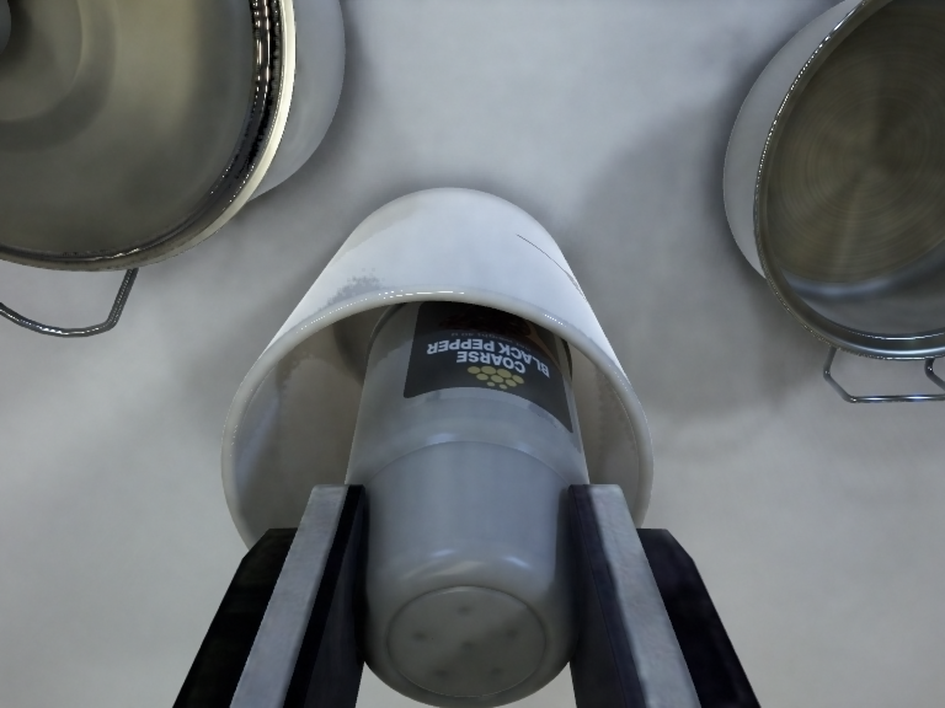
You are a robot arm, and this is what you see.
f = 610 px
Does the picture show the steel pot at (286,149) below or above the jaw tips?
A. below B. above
B. above
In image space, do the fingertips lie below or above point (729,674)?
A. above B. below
A. above
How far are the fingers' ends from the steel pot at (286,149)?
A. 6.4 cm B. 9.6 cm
B. 9.6 cm
